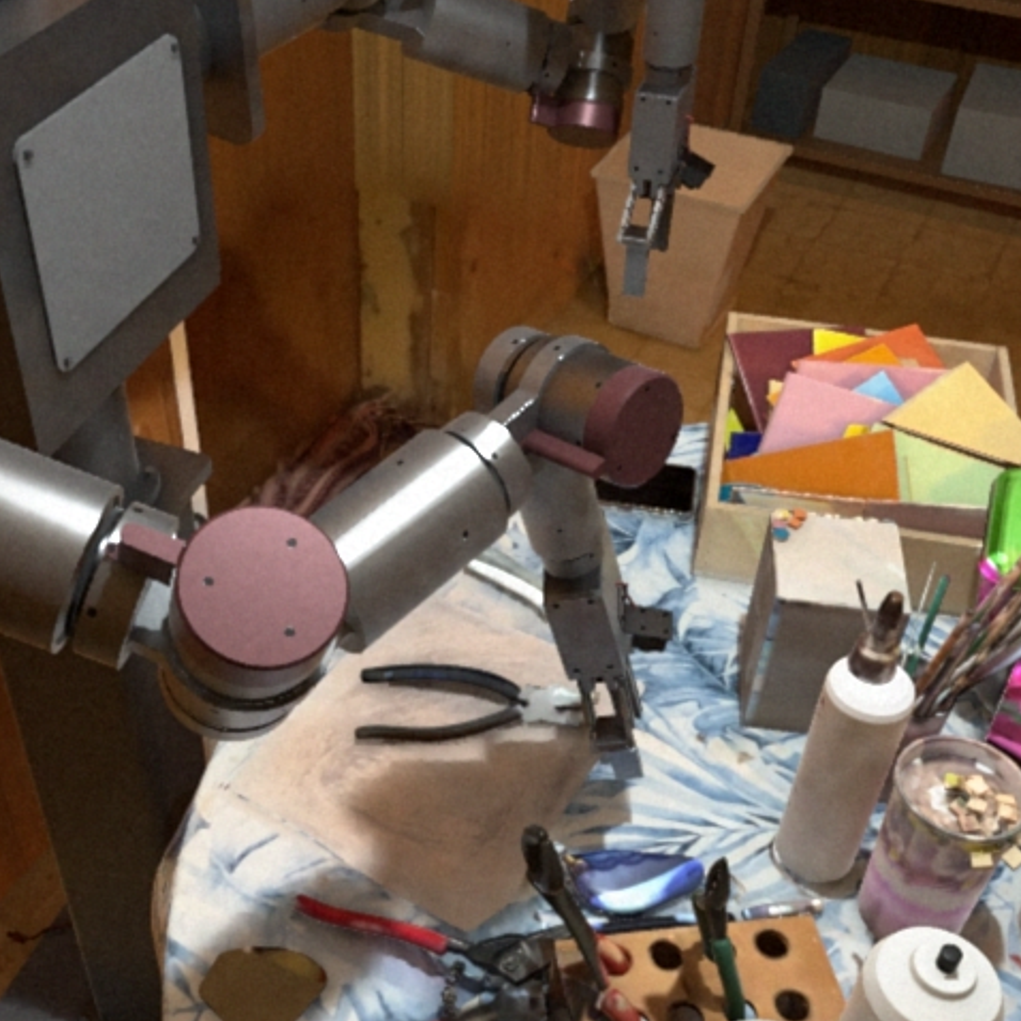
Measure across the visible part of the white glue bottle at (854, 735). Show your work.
Physical span ≈ 5.8 cm
Edges: (811, 721), (896, 750)
Span in the image = sqrt((896 - 811)^2 + (750 - 721)^2) = 90 px
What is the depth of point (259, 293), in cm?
225.1
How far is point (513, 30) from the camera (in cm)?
131.4
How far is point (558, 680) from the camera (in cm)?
116.4
